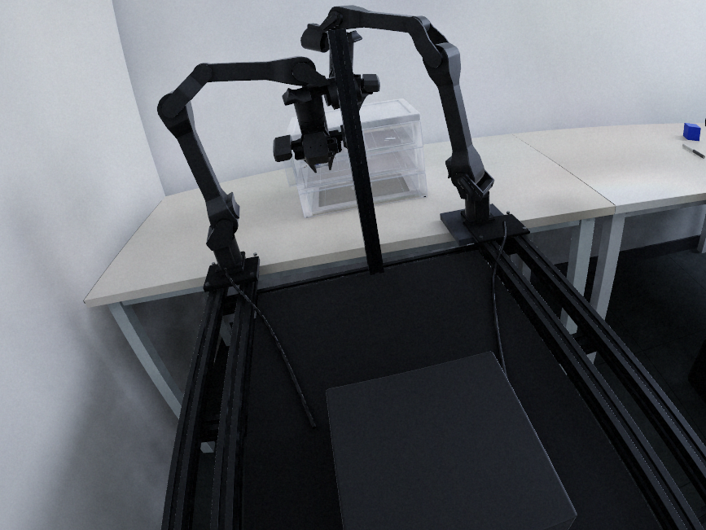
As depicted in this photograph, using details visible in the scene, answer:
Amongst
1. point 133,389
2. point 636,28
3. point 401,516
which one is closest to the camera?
point 401,516

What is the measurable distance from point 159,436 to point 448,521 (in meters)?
1.184

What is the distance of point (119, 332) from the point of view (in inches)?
44.98

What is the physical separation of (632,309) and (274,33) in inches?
73.23

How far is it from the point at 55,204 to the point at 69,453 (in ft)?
2.052

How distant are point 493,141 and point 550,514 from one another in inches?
54.80

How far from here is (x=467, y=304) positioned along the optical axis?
74.1cm

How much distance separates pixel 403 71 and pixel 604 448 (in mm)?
1348

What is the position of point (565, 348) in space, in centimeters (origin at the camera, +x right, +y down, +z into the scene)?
(31.9, 12.5, 57.3)

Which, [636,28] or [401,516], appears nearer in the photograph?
[401,516]

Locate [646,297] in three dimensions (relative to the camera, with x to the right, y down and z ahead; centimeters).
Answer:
(138.0, 15.1, 165.3)

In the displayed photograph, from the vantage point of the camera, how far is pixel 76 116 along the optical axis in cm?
101.3

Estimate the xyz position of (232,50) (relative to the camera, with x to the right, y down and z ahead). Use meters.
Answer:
(-0.433, -0.753, 1.325)

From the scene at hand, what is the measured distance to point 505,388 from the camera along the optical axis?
1.588ft

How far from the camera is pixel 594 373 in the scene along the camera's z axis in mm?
520

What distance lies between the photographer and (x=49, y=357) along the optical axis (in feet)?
2.670

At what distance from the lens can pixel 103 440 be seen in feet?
3.079

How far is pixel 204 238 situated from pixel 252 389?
0.632 meters

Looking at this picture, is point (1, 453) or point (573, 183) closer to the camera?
point (1, 453)

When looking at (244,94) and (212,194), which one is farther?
(244,94)

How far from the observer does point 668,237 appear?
1.839 meters

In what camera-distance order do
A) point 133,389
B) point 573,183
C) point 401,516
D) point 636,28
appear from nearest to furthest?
point 401,516 < point 573,183 < point 133,389 < point 636,28

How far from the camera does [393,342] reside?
0.694 m
